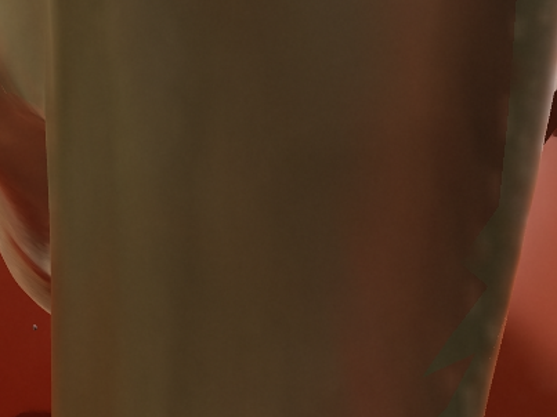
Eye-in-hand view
Check whether point column 4, row 141 lies at a greater depth than point column 60, row 43. Answer yes or no. Answer: Yes
From this vantage point, how far off is point column 263, row 413? A rough figure will do. Tell me briefly. Answer: Maybe 3 cm.
